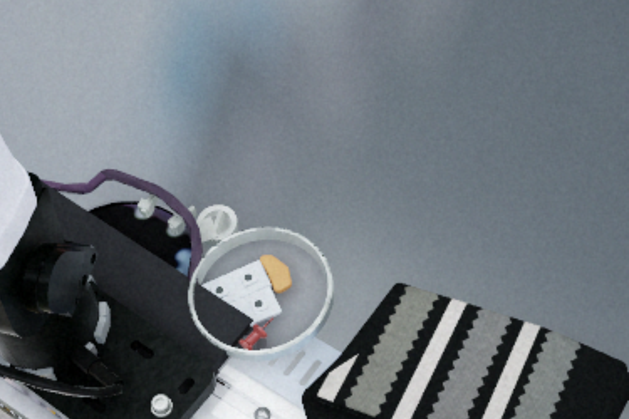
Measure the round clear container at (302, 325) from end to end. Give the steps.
Real size ≈ 8.2 cm
Opposite edges: (212, 343), (312, 243)
Size in pixels = √((312 - 212)² + (343 - 243)²) = 141 px
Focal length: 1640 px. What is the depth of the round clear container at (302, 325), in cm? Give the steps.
Distance from the camera = focal length · real size / size in pixels = 1640 · 8.2 / 141 = 95.4 cm
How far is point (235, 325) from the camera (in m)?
0.92
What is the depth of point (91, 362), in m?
0.89
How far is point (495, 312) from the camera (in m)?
0.89
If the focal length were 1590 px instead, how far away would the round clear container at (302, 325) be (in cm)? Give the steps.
Distance from the camera = focal length · real size / size in pixels = 1590 · 8.2 / 141 = 92.5 cm
